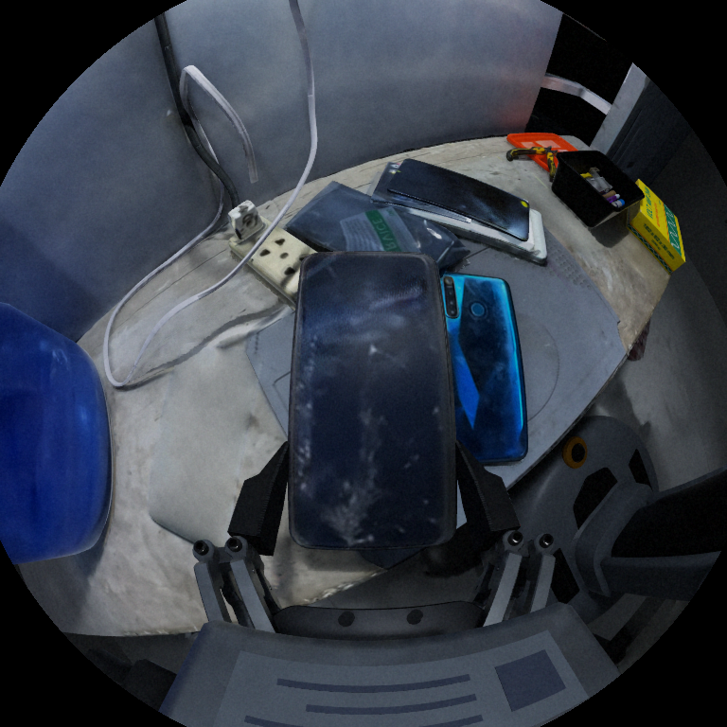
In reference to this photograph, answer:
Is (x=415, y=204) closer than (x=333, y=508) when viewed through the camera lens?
No

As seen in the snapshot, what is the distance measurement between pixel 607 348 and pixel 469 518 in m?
0.25

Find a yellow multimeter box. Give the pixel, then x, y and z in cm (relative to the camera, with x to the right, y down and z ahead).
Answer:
[638,224], at (44.3, -22.3, 24.9)

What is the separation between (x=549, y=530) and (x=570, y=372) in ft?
1.42

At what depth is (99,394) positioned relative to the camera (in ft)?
0.64

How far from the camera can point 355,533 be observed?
0.12 m

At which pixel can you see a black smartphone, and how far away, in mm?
(345, 366), 145 mm

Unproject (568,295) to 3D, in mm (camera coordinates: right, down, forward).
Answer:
(215, -71, 232)

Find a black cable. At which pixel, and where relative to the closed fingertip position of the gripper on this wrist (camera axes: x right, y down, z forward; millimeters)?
(190,126), offset (-158, -249, 3)

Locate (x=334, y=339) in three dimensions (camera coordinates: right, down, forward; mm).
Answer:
(-16, -13, 150)

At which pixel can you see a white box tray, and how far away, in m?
[494, 232], 0.234 m

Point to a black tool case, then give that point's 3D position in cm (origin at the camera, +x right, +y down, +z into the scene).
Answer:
[568, 171], at (26.9, -25.2, 23.3)

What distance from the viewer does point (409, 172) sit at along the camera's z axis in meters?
0.25

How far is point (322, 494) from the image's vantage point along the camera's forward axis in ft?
0.42

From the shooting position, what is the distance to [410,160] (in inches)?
10.15

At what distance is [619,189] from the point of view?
0.27 m

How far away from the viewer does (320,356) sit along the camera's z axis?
0.15 meters

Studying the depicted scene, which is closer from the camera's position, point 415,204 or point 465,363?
point 465,363

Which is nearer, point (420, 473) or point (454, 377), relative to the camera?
point (420, 473)

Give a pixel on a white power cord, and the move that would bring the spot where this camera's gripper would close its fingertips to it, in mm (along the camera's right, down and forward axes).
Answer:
(171, 314), offset (-156, -77, 36)

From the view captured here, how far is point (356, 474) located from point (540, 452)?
163 mm

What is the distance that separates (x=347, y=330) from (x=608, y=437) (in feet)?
2.23

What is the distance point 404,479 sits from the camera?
129mm
